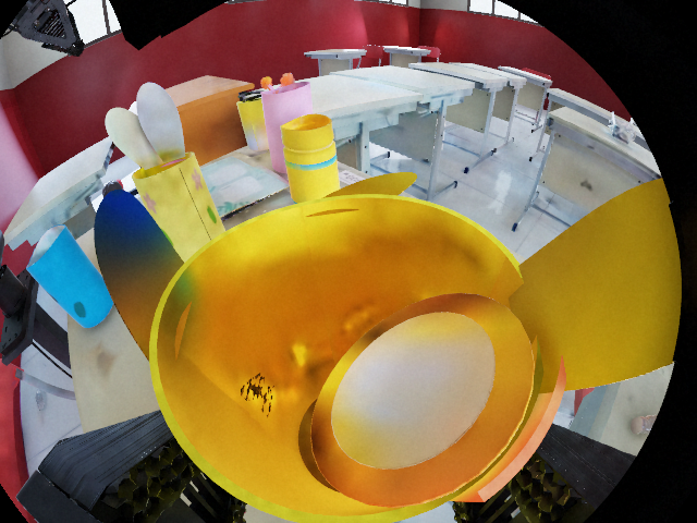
- At what distance from the camera does the blue cup at 72,292 appear, in mm? Spell it out.
- two hundred millimetres
- Pixel 487,82: how much farther than pixel 155,133, in mm? Spell it out.
- one thousand one hundred ninety-eight millimetres
- If I drew a straight line from the blue cup at 72,292 to pixel 259,373, how long would it be, in mm? Spell it out.
- two hundred eighty-seven millimetres
- Is the bright yellow cup at 341,313 more than 52 millimetres from where the picture was taken? Write 1 for yes and 0 for no.
- 1
- How far does the camera sit from pixel 190,111, in mm? Spell it out.
- nine hundred thirty millimetres
- Could you estimate how far pixel 259,373 is from the camera, in mm? Spell it out.
- eighty-seven millimetres
- What is the Euclidean distance between the bright yellow cup at 341,313 and pixel 190,111, in mm? Spell it out.
- one thousand two hundred twenty-six millimetres
